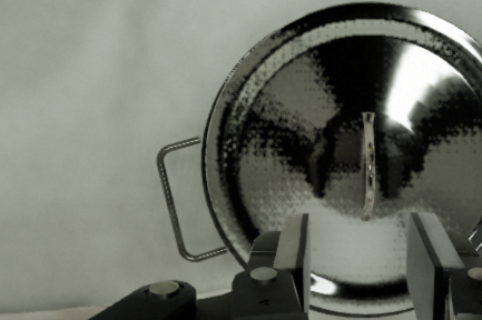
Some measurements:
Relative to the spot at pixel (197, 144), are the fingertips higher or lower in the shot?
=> lower
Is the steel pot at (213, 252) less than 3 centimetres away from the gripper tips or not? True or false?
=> false
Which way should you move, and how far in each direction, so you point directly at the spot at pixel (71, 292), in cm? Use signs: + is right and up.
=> (-10.9, -4.8)
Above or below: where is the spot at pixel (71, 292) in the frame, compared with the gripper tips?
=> below
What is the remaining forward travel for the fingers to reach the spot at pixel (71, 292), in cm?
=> 6.9
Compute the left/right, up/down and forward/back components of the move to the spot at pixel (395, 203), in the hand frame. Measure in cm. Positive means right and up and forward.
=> (1.3, 0.3, 2.8)
